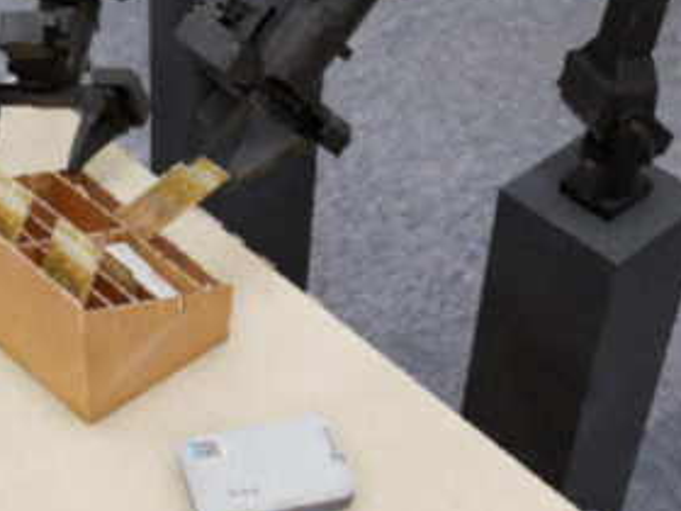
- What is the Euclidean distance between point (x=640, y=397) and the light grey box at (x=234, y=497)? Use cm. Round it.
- 64 cm
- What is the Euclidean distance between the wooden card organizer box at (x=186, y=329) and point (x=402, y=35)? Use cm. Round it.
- 173 cm
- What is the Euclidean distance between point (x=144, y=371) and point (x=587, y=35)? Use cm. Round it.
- 186 cm
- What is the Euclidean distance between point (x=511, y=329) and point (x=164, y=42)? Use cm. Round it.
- 52 cm
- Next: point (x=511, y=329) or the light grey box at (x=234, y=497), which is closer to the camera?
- The light grey box at (x=234, y=497)
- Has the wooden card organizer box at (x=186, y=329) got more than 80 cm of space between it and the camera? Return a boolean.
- True
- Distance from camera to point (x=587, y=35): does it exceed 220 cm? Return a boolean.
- True
